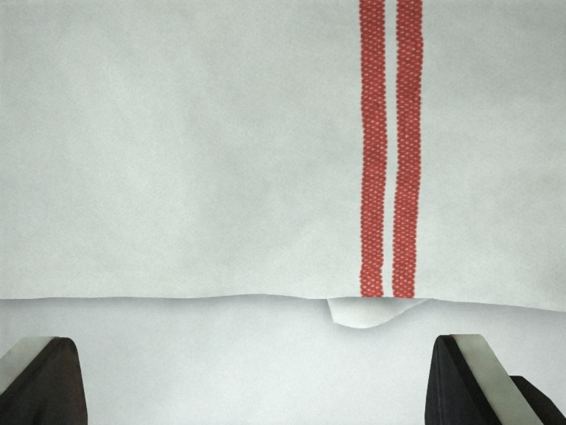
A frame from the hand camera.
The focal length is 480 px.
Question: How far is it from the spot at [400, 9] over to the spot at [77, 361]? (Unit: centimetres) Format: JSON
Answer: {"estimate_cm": 17.0}

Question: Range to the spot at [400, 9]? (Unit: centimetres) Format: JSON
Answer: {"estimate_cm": 18.7}

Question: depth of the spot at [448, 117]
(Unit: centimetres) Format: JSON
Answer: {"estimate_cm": 19.9}

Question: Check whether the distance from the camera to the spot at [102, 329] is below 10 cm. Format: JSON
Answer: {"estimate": false}

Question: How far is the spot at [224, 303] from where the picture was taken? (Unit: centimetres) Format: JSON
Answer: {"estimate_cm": 24.3}

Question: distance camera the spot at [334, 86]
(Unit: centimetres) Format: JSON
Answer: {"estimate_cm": 19.6}

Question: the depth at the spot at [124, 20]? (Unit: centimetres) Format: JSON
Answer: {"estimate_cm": 19.4}

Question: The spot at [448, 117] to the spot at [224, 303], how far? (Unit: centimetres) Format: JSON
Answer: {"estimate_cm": 13.8}

